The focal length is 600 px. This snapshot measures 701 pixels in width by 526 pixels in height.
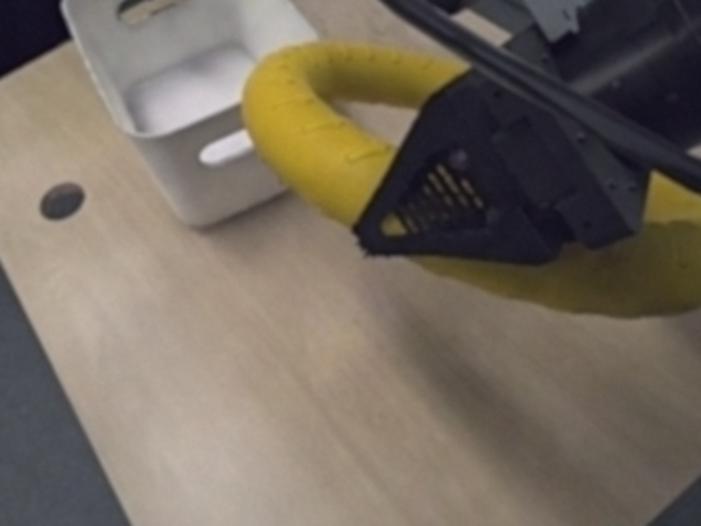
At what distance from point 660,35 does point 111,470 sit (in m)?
0.461

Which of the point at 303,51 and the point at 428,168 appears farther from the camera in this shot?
the point at 303,51

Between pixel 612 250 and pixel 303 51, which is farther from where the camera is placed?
pixel 303 51

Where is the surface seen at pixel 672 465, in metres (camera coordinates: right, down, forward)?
(0.217, 0.140, 0.463)

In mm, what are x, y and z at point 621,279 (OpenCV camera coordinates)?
(100, 5, 247)

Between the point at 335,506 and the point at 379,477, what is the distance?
39 millimetres

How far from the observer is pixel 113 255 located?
56.9 centimetres

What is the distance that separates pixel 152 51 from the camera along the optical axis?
0.666 m

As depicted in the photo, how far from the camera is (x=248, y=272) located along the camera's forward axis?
554mm

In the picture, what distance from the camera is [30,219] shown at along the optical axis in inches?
23.48

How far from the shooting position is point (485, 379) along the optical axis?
49.7 cm

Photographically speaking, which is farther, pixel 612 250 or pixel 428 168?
pixel 612 250

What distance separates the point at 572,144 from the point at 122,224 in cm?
51.0

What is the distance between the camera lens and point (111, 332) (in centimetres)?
52.6

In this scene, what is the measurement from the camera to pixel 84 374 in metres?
0.505

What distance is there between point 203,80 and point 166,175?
0.770ft

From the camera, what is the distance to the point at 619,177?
0.192m
